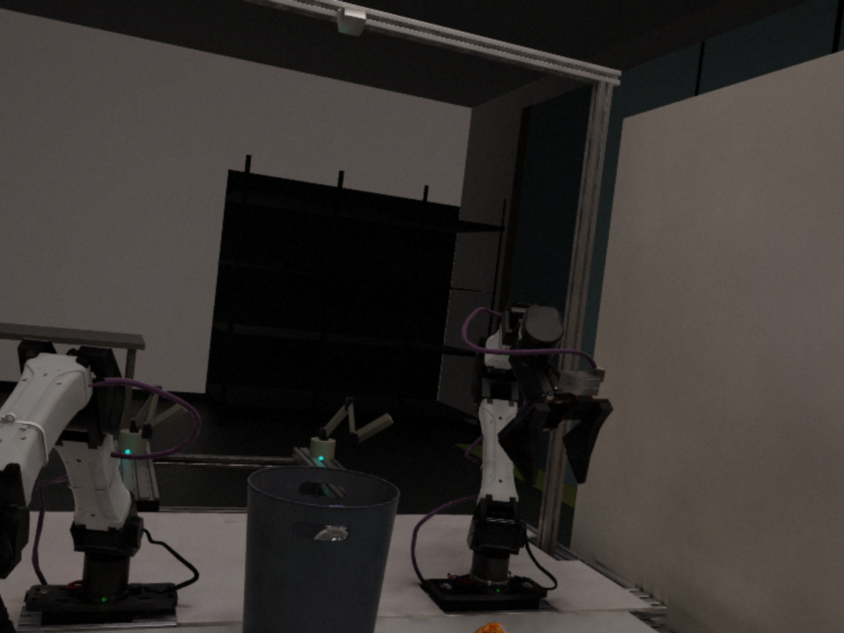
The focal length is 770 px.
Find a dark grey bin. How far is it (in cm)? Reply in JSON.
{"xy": [285, 562], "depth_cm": 88.4}
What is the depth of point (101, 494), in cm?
96.0
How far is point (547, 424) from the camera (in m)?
1.137
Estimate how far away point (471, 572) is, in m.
1.285
